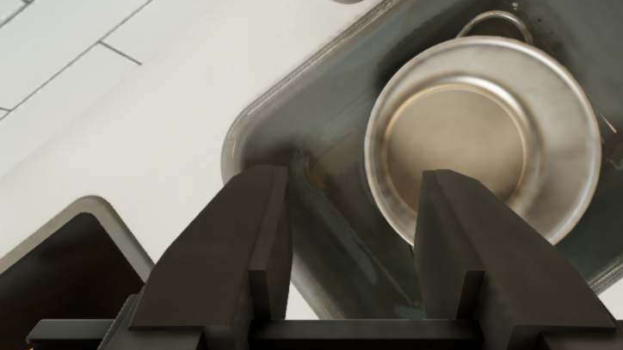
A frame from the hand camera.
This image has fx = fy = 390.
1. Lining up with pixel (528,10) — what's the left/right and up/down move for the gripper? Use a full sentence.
The horizontal and vertical correction to target pixel (528,10) is 12.1 centimetres right and 2.5 centimetres up.
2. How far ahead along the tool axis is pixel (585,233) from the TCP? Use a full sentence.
Projected onto the approach axis, the distance from the fingertips to pixel (585,233) comes to 10.2 centimetres.
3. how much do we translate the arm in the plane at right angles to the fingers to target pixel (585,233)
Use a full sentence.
In the plane perpendicular to the gripper's axis, the tool must move to align with pixel (585,233) by 14.0 centimetres right and 8.4 centimetres down.
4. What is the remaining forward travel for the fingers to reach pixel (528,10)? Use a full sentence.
Depth-wise, along the approach, pixel (528,10) lies in front of the fingers by 19.1 centimetres.
